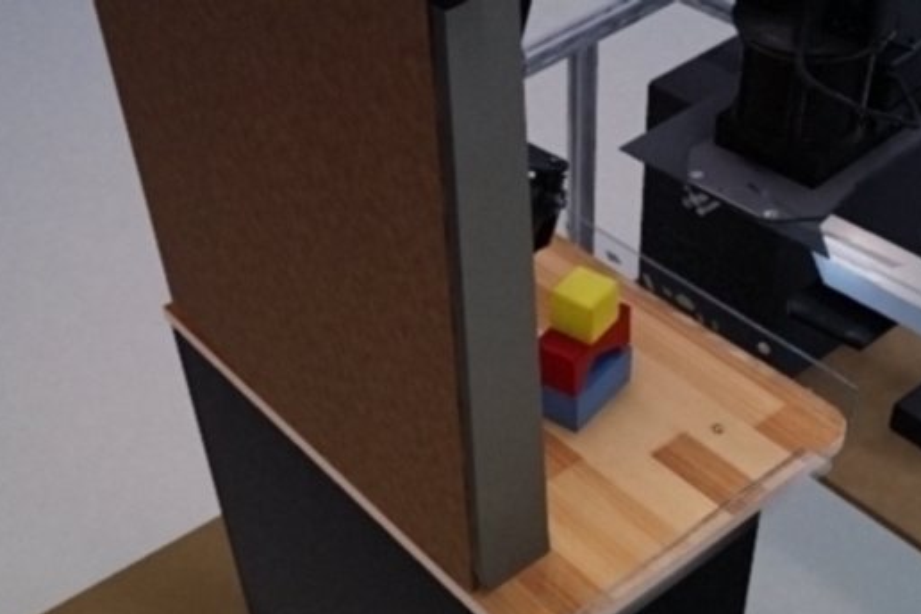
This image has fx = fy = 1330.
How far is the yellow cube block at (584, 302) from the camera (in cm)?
77.1
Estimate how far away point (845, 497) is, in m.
1.215
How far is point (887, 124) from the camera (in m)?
0.919
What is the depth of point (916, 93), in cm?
92.4
